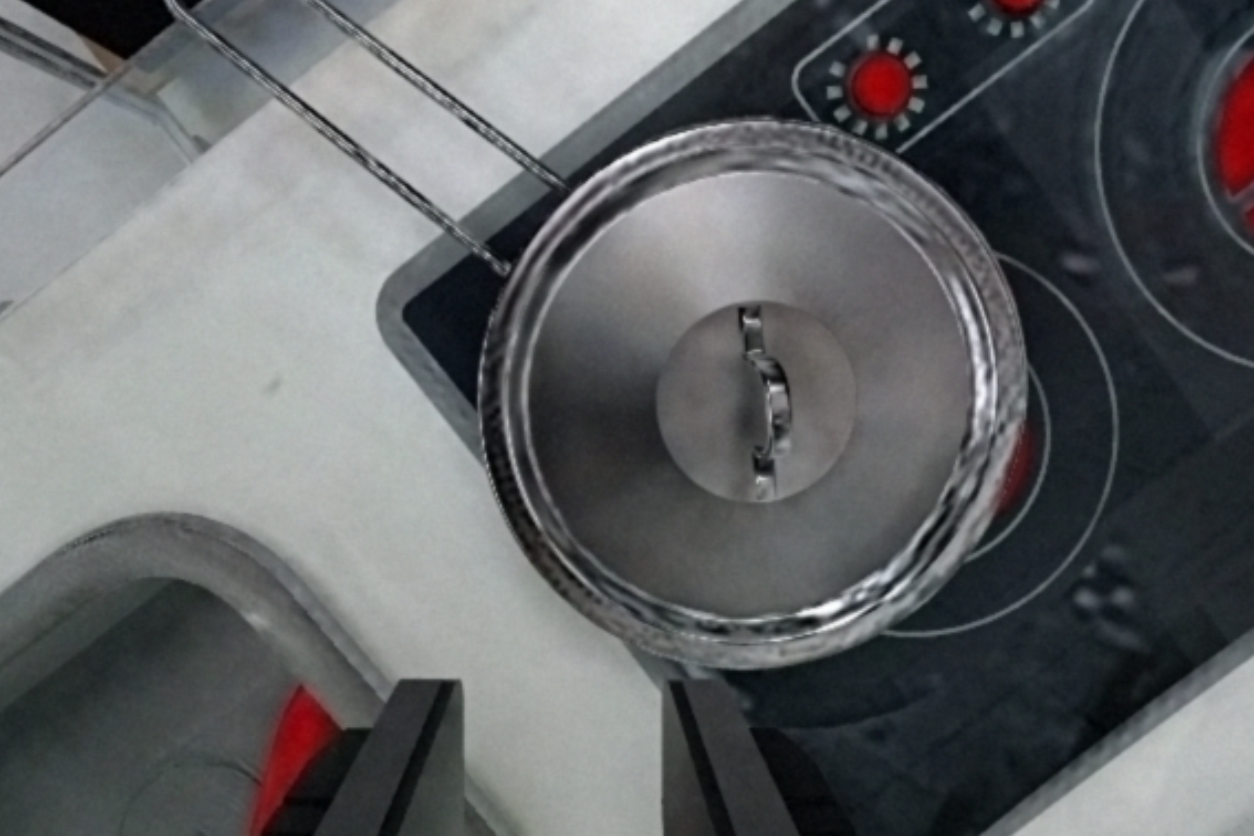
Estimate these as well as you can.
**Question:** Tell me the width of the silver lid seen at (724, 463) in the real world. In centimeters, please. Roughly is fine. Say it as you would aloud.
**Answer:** Ten centimetres

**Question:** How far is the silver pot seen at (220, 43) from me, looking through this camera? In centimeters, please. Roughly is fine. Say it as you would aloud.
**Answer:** Ten centimetres

